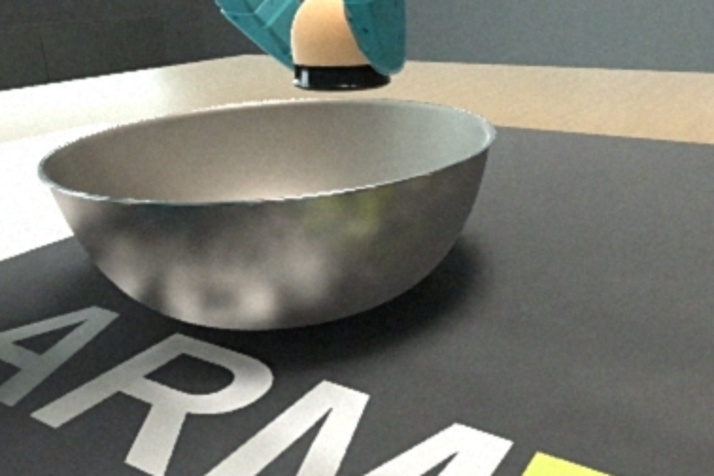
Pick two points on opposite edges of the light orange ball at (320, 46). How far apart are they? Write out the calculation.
True size ~ 2.4 cm
Opposite edges: (298, 11), (349, 92)
Apparent size = sqrt((349 - 298)**2 + (92 - 11)**2) = 96 px
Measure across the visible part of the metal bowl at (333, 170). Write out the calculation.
True size ~ 9.4 cm
Opposite edges: (70, 228), (475, 201)
Apparent size = sqrt((475 - 70)**2 + (228 - 201)**2) = 406 px
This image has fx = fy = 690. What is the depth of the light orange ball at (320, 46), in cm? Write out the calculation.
Depth = focal length * true size / apparent size = 690 * 2.4 / 96 = 17.2 cm
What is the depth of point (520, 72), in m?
0.625
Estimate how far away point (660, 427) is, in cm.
13.3
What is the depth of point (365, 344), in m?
0.168
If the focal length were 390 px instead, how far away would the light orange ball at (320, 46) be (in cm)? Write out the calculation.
Depth = focal length * true size / apparent size = 390 * 2.4 / 96 = 9.8 cm
